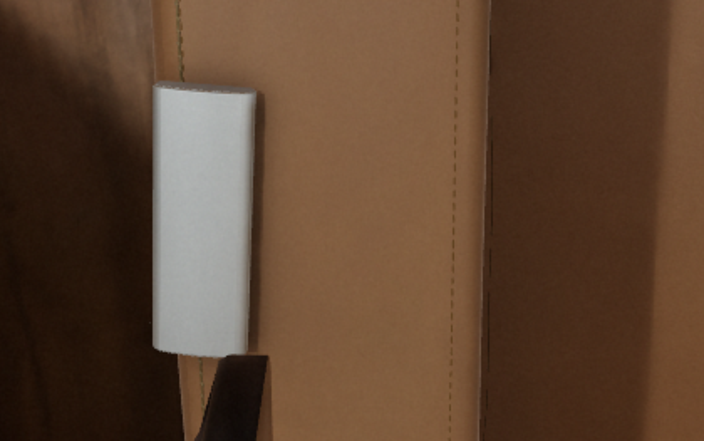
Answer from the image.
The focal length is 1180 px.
| viewer distance to the spot at 587,218 | 24.8 inches |
| depth to the spot at 610,150 | 24.1 inches |
| measured depth of the spot at 703,240 | 24.4 inches |
| the spot at 664,300 depth estimate | 25.2 inches |
| the spot at 537,104 depth from viewpoint | 24.1 inches |
| distance from camera to the spot at 201,136 | 14.5 inches |
| depth at the spot at 584,81 | 23.7 inches |
